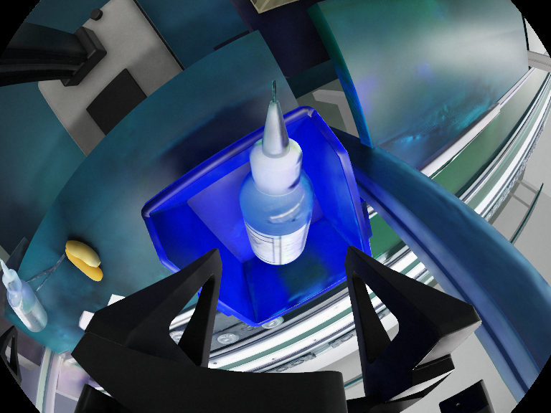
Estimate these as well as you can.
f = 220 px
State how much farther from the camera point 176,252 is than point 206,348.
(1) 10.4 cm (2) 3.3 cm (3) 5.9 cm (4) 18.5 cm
3
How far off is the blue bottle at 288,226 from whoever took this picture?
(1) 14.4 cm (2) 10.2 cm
1
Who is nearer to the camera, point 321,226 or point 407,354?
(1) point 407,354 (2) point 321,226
1
